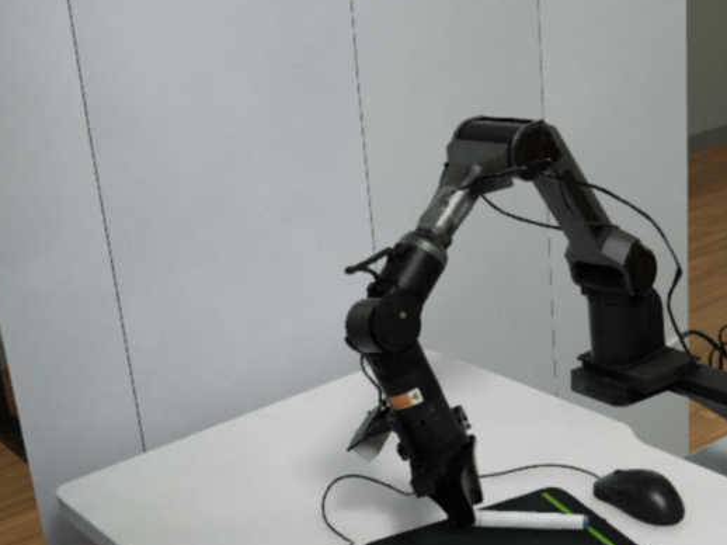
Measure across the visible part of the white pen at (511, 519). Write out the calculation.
Actual span ≈ 7.8 cm
Opposite edges: (480, 518), (552, 521)
Span in the image = √((552 - 480)² + (521 - 518)²) = 72 px
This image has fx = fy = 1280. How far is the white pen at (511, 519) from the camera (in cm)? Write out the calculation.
Distance = focal length · actual span / span in the image = 1280 · 7.8 / 72 = 138.7 cm
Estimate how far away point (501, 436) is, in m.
1.590
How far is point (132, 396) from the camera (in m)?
1.646
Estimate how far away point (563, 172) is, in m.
1.473
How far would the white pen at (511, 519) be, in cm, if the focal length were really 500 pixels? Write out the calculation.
Distance = focal length · actual span / span in the image = 500 · 7.8 / 72 = 54.2 cm
